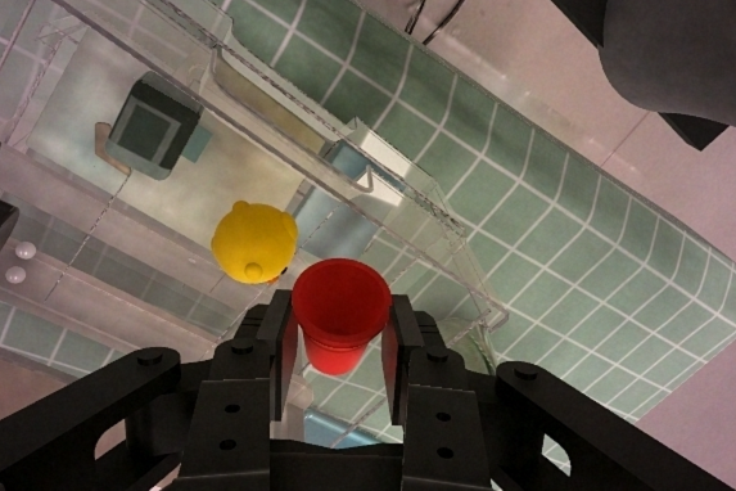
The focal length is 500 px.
(1) Is the breadth of the small red tapered cylinder smaller than 0.012 m? Answer in JSON.
Solution: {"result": false}
(2) To grasp the round yellow toy, what opening width is needed (m)? Answer in JSON.
Solution: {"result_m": 0.033}
